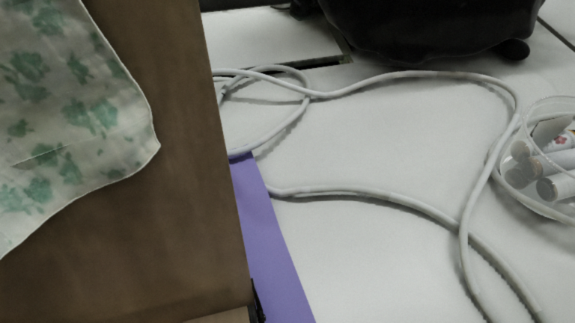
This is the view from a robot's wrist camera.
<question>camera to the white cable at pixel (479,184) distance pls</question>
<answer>Approximately 36 centimeters.</answer>
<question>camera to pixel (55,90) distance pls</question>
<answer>Approximately 18 centimeters.</answer>
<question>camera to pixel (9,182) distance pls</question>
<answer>Approximately 19 centimeters.</answer>
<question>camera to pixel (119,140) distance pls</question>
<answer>Approximately 19 centimeters.</answer>
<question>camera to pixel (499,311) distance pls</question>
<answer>Approximately 31 centimeters.</answer>
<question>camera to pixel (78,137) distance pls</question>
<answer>Approximately 19 centimeters.</answer>
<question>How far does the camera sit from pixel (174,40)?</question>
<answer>Approximately 18 centimeters.</answer>
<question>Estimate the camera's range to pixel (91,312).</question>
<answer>Approximately 25 centimeters.</answer>
